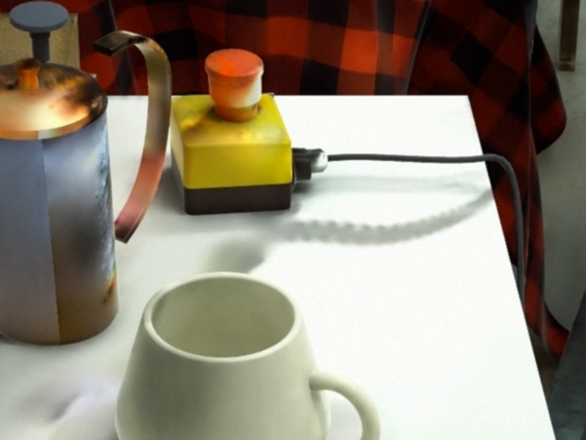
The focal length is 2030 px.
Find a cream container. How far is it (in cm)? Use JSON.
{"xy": [213, 401], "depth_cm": 110.4}
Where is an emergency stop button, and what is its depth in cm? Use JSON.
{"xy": [227, 129], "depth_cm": 138.2}
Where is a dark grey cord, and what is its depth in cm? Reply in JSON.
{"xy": [491, 157], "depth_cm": 146.4}
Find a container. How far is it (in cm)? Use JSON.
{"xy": [52, 198], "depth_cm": 119.8}
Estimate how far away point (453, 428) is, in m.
1.225
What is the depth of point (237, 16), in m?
1.958
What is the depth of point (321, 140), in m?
1.499
